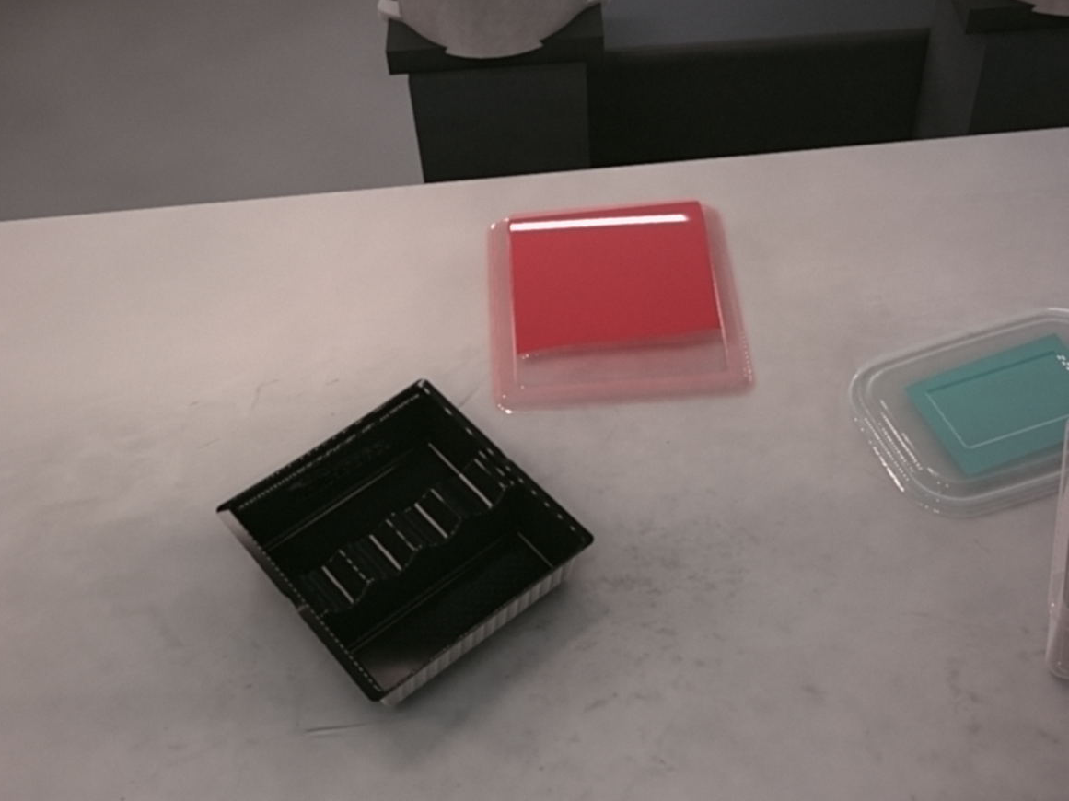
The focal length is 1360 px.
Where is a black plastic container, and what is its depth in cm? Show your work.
Position in the image: (377, 519)
Opposite edges: (300, 616), (502, 452)
Apparent size = √((502 - 300)² + (616 - 452)²) = 260 px
Physical size ≈ 14.5 cm
Distance = focal length × physical size / apparent size = 1360 × 14.5 / 260 = 75.8 cm
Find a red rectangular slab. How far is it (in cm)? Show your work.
Position in the image: (587, 296)
Opposite edges: (488, 314), (738, 295)
Apparent size = √((738 - 488)² + (314 - 295)²) = 251 px
Physical size ≈ 16.1 cm
Distance = focal length × physical size / apparent size = 1360 × 16.1 / 251 = 87.2 cm
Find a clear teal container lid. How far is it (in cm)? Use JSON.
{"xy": [963, 398], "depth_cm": 79.8}
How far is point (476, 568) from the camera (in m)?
0.76
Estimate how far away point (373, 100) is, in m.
2.28
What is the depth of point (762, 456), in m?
0.79
